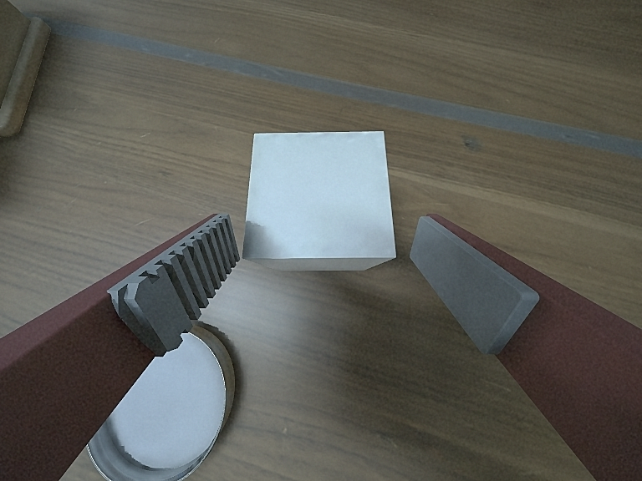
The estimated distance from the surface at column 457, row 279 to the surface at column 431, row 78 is 233 mm.
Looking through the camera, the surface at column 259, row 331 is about 134 mm away.
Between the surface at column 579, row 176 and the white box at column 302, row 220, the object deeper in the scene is the surface at column 579, row 176.
